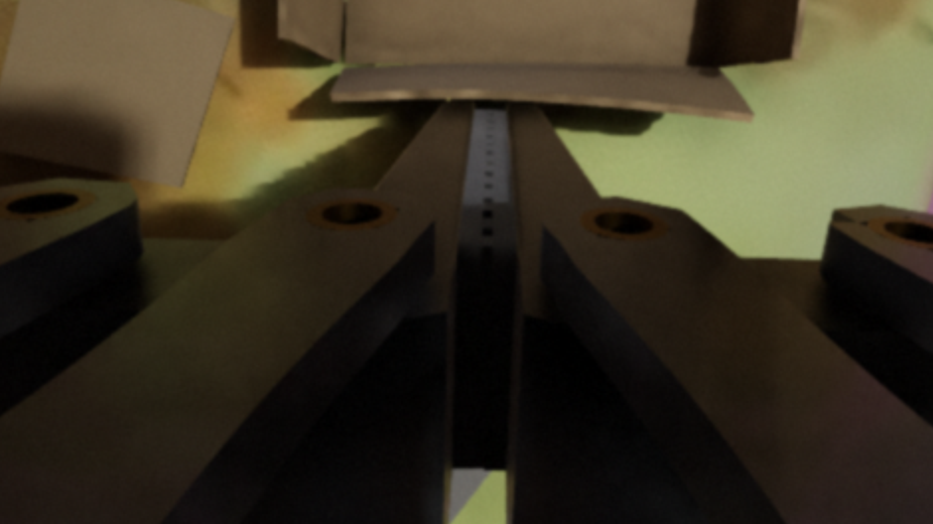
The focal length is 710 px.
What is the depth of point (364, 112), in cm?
12.5
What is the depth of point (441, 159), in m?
0.076
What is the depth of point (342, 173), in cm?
12.6
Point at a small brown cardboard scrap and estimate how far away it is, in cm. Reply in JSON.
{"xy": [66, 90], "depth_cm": 12.1}
